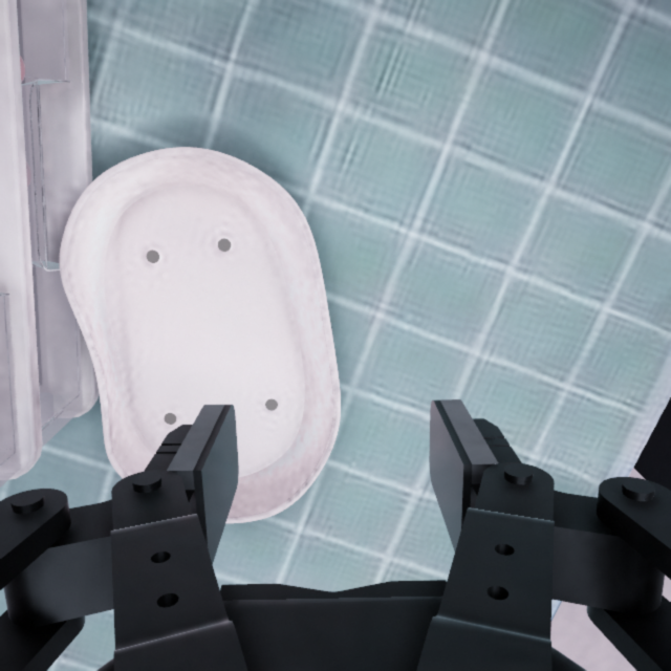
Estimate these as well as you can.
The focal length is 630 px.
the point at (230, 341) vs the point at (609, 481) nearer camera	point at (609, 481)
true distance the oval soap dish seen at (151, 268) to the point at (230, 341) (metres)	0.047
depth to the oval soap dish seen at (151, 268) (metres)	0.277
